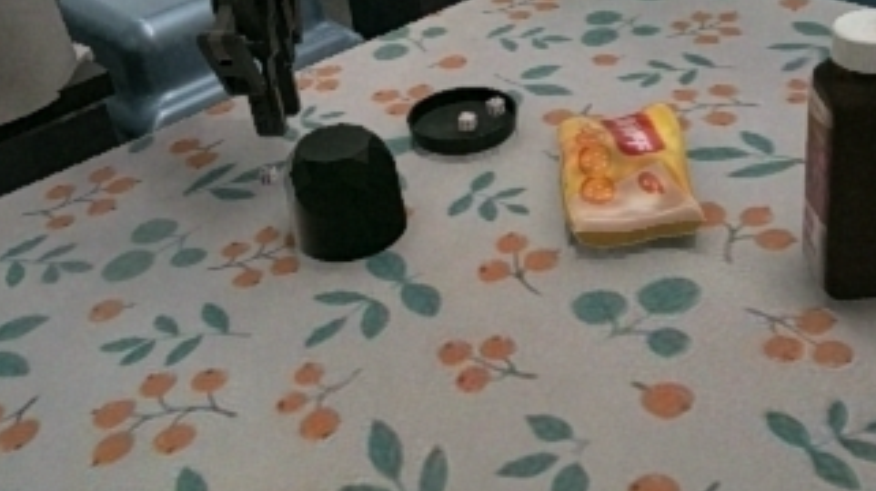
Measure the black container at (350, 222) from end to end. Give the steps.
Real size ≈ 9.0 cm
Opposite edges: (329, 125), (357, 261)
Apparent size = √((357 − 329)² + (261 − 125)²) = 139 px
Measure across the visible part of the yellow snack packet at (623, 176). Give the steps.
Real size ≈ 8.1 cm
Opposite edges: (562, 188), (687, 165)
Apparent size = √((687 − 562)² + (188 − 165)²) = 127 px
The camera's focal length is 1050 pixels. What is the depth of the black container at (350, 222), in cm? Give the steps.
Depth = focal length × real size / apparent size = 1050 × 9.0 / 139 = 68.0 cm
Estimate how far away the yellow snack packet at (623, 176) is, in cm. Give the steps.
Depth = focal length × real size / apparent size = 1050 × 8.1 / 127 = 67.0 cm
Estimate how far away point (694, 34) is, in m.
0.90
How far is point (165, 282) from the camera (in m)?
0.68
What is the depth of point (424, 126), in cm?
80.8
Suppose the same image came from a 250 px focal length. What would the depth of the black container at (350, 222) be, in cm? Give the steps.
Depth = focal length × real size / apparent size = 250 × 9.0 / 139 = 16.2 cm
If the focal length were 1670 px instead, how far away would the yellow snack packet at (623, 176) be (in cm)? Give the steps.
Depth = focal length × real size / apparent size = 1670 × 8.1 / 127 = 106.5 cm
